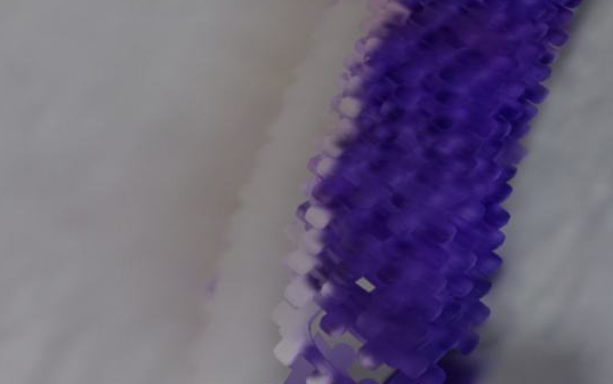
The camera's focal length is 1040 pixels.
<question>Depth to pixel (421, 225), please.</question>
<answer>30.1 cm.</answer>
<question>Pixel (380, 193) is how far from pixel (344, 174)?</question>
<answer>1.3 cm.</answer>
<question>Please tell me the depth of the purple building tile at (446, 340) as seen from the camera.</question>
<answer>29.6 cm.</answer>
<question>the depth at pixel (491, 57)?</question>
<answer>32.1 cm.</answer>
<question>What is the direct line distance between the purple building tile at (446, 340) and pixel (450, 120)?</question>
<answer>6.5 cm.</answer>
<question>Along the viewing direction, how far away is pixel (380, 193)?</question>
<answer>30.8 cm.</answer>
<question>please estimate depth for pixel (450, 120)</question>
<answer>31.1 cm.</answer>
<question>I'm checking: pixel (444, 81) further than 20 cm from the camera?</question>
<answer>Yep.</answer>
